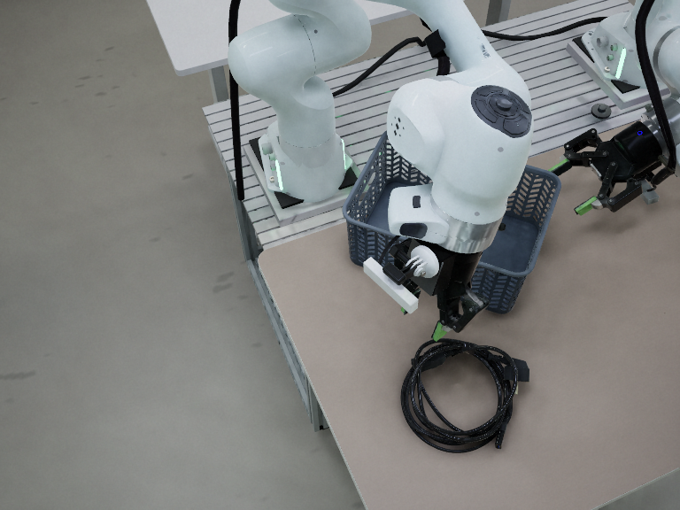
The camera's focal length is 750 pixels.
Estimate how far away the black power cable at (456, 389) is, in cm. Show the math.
True span ≈ 14.4 cm
Edges: (410, 381), (510, 400)
Span in the image = √((510 − 410)² + (400 − 381)²) = 102 px
Depth = focal length × true span / span in the image = 750 × 14.4 / 102 = 105.9 cm
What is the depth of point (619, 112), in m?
1.70
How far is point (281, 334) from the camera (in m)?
2.09
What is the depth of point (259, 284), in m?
2.19
